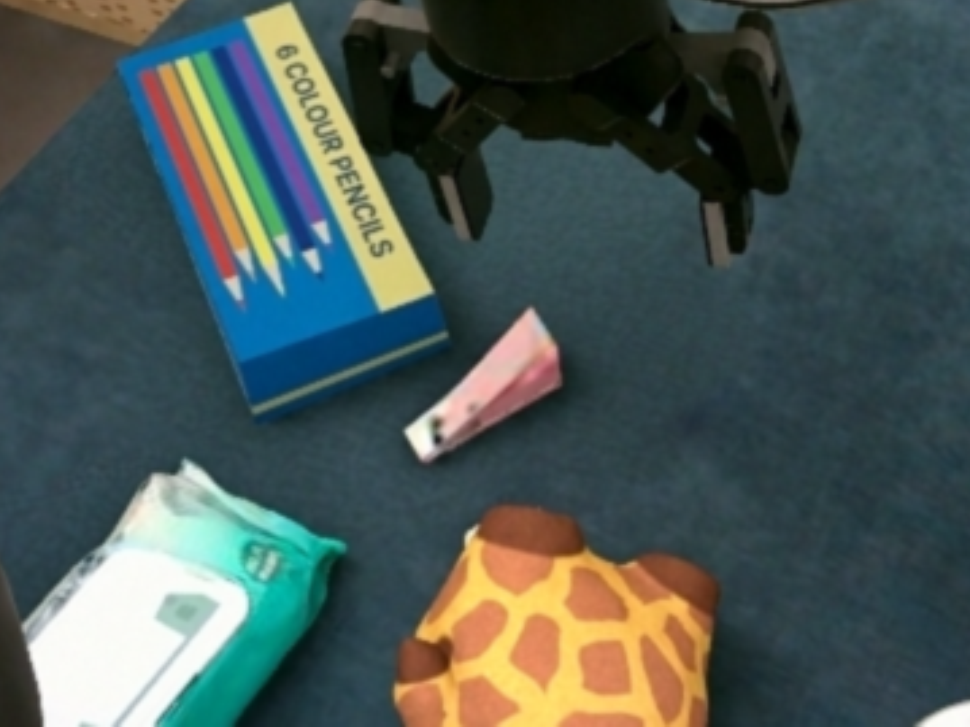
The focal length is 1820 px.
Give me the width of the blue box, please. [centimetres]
Probably around 9.7 cm.

